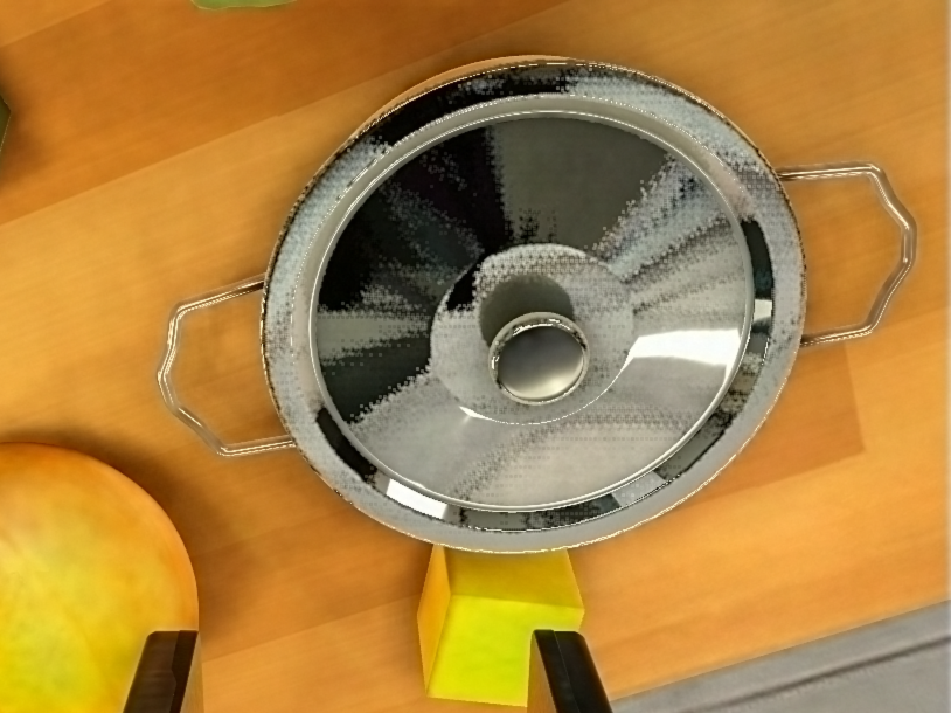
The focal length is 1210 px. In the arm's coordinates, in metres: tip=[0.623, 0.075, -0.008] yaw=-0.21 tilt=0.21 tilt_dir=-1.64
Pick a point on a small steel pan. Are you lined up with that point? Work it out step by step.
Small steel pan: pixel (827, 170)
Spot straight below the gripper: (352, 426)
Error right in the image: about 0.085 m
Error up in the image: about 0.049 m
Image right, in the arm's axes = (cos(yaw), sin(yaw)) = (cos(-0.21), sin(-0.21)) = (0.978, -0.208)
Image up, in the arm's axes = (-sin(yaw), cos(yaw)) = (0.208, 0.978)
Move = error right * image right + error up * image up = 0.085 * (0.978, -0.208) + 0.049 * (0.208, 0.978) = (0.093, 0.030) m
Target = tip + move = (0.623, 0.075) + (0.093, 0.030) = (0.716, 0.105) m
Distance to move = sqrt(0.093^2 + 0.030^2) = 0.098 m
Lined up (within 0.02 m)? 0.098 >= 0.02, so no
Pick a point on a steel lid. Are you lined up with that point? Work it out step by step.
Steel lid: pixel (409, 305)
Spot straight below the gripper: (352, 426)
Error right in the image: about 0.010 m
Error up in the image: about 0.027 m
Image right, in the arm's axes = (cos(yaw), sin(yaw)) = (cos(-0.21), sin(-0.21)) = (0.978, -0.208)
Image up, in the arm's axes = (-sin(yaw), cos(yaw)) = (0.208, 0.978)
Move = error right * image right + error up * image up = 0.010 * (0.978, -0.208) + 0.027 * (0.208, 0.978) = (0.015, 0.024) m
Target = tip + move = (0.623, 0.075) + (0.015, 0.024) = (0.638, 0.099) m
Distance to move = sqrt(0.015^2 + 0.024^2) = 0.028 m
Lined up (within 0.02 m)? 0.028 >= 0.02, so no
